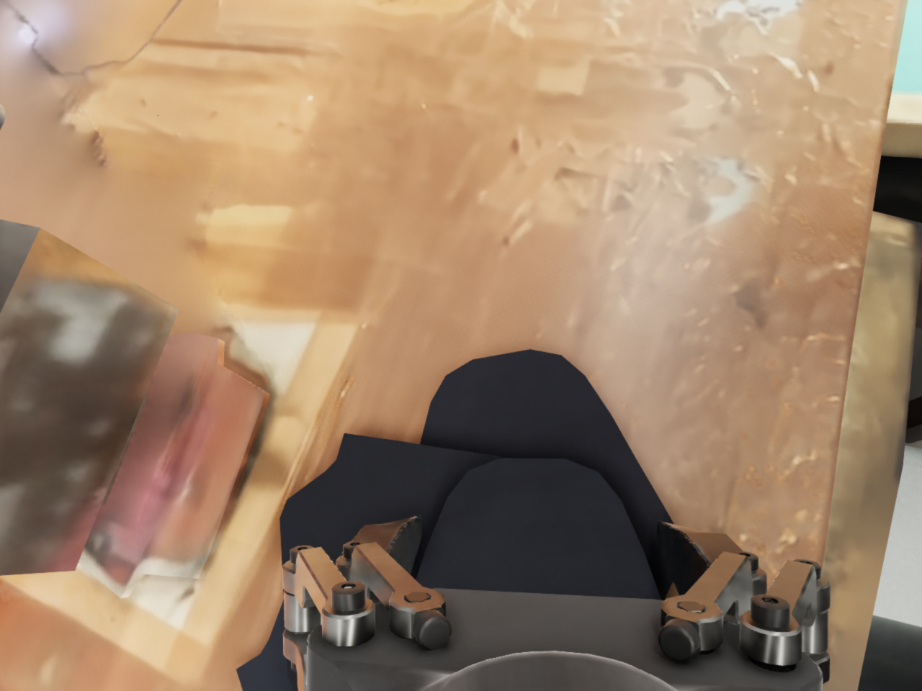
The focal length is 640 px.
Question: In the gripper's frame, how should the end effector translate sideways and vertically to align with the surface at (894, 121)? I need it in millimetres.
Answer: right 259 millimetres, then up 220 millimetres

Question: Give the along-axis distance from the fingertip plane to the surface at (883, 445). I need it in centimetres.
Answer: 9.9 centimetres

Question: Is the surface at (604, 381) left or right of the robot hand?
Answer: right

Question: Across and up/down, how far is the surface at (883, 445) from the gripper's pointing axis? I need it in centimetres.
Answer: right 17.2 centimetres, then up 1.3 centimetres

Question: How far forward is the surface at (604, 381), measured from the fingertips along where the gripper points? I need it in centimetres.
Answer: 2.7 centimetres

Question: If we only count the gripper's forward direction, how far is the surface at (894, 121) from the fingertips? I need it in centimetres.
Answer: 25.4 centimetres

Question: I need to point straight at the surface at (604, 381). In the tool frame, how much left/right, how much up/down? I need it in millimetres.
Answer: right 27 millimetres, then up 50 millimetres

